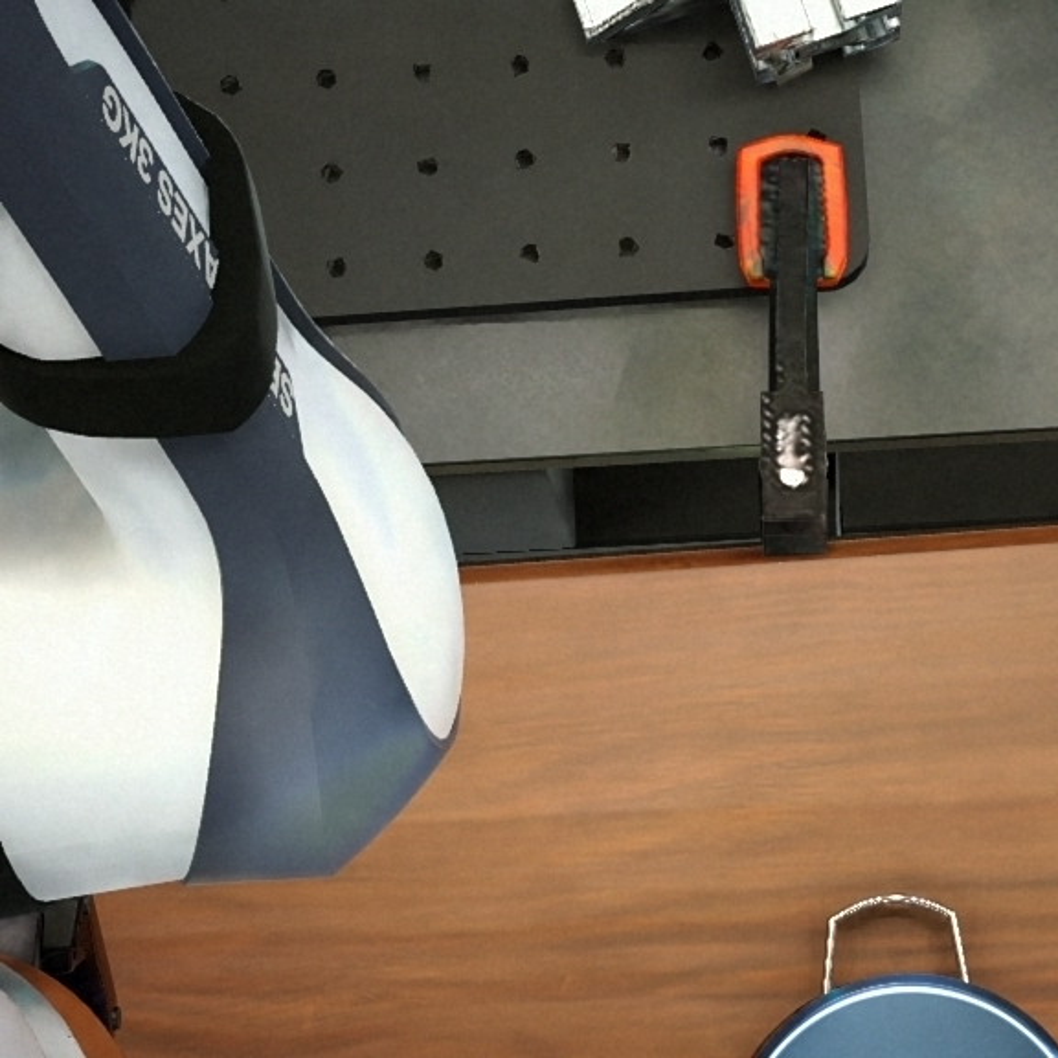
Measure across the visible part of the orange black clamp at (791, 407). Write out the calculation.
Actual span ≈ 11.0 cm
Opposite edges: (791, 135), (791, 556)
Span in the image = 556 - 135 = 421 px
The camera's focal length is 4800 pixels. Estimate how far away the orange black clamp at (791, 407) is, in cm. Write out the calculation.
Distance = focal length × actual span / span in the image = 4800 × 11.0 / 421 = 125.4 cm
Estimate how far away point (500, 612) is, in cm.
123.0
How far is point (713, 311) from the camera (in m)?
1.26
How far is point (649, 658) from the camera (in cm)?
122.7
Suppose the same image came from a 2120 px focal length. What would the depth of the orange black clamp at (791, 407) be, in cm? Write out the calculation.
Distance = focal length × actual span / span in the image = 2120 × 11.0 / 421 = 55.4 cm
